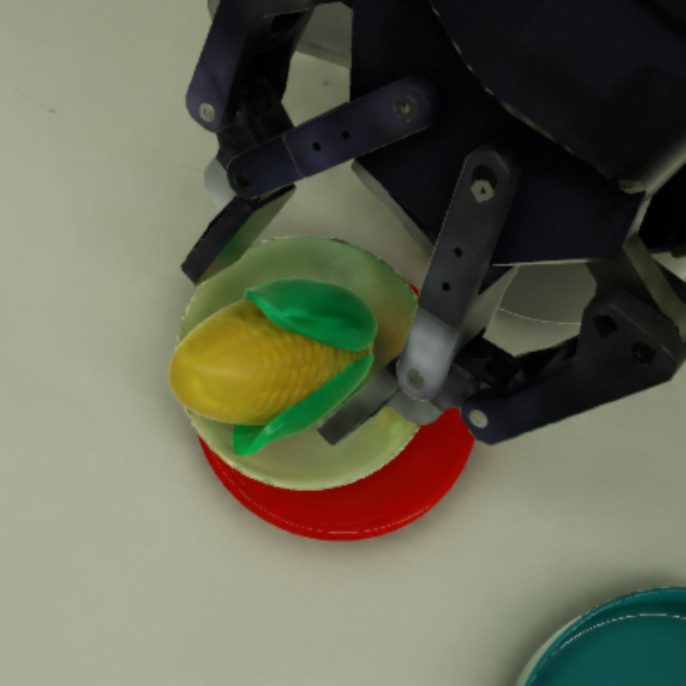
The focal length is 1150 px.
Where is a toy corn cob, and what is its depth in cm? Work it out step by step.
Location: (285, 336)
Opposite edges: (234, 302), (321, 418)
Size in pixels = sqrt((321 - 234)^2 + (418 - 302)^2) = 145 px
Real size ≈ 4.5 cm
Depth = focal length * real size / size in pixels = 1150 * 4.5 / 145 = 35.7 cm
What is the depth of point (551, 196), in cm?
24.9
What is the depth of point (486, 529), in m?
0.381
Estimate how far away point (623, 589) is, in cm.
37.5
